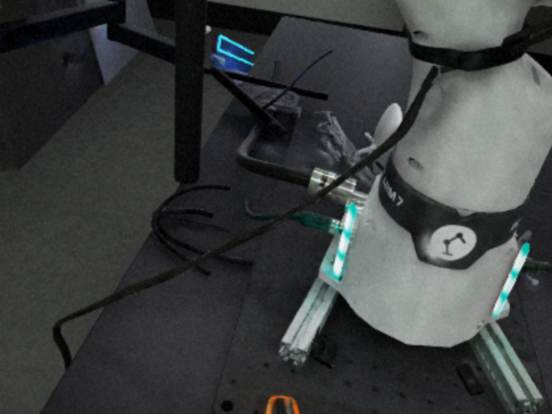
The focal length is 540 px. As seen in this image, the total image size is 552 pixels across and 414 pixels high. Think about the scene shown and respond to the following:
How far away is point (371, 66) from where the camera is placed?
46.53 inches

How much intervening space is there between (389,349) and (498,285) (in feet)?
0.398

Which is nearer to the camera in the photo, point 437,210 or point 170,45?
point 437,210

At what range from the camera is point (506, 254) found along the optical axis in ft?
1.538

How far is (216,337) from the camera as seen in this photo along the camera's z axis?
0.529 metres

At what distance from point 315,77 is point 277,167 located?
0.577 metres

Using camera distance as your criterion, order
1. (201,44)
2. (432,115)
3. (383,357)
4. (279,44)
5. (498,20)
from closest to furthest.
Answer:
(498,20) → (432,115) → (383,357) → (201,44) → (279,44)

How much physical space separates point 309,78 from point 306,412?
29.98 inches

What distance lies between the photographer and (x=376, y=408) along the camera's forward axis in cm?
47.3

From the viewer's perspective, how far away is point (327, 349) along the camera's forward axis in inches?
20.14

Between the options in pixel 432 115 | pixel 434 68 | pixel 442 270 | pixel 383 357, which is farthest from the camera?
pixel 383 357

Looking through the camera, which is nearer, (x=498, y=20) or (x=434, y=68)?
(x=498, y=20)

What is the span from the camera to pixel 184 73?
25.01 inches

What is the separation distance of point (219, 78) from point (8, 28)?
0.433m

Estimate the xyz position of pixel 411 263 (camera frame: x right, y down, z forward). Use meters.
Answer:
(0.112, 0.047, 0.449)

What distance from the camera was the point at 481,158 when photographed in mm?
383

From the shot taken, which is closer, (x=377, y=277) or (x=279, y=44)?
(x=377, y=277)

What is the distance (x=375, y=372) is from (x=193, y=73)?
0.389 meters

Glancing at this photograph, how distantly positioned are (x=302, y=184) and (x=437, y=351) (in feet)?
0.706

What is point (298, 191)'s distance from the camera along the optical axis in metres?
0.734

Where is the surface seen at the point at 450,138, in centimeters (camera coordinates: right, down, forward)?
(12.4, -4.9, 38.6)

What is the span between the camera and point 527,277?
1.855 feet

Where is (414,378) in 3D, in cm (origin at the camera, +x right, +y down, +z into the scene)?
(13.1, 16.2, 50.4)
